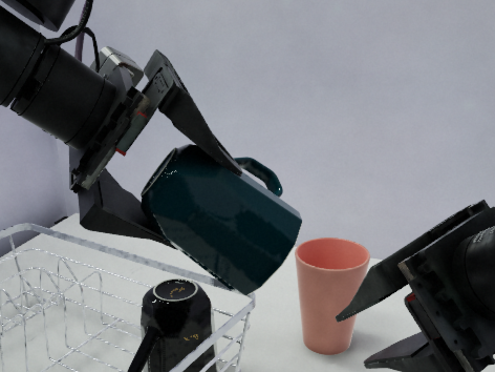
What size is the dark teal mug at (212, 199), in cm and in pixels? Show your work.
Physical size ≈ 11.8 cm
Edge pixels: (162, 161), (287, 258)
Size in pixels = √((287 - 162)² + (258 - 161)²) = 158 px
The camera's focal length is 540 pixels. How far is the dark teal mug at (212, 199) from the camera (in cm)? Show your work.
Distance = focal length · physical size / size in pixels = 540 · 11.8 / 158 = 40.3 cm
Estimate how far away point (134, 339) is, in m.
0.72
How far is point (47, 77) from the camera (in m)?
0.36
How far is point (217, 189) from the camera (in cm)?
39.4
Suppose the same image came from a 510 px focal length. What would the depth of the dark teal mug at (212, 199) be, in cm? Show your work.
Distance = focal length · physical size / size in pixels = 510 · 11.8 / 158 = 38.1 cm
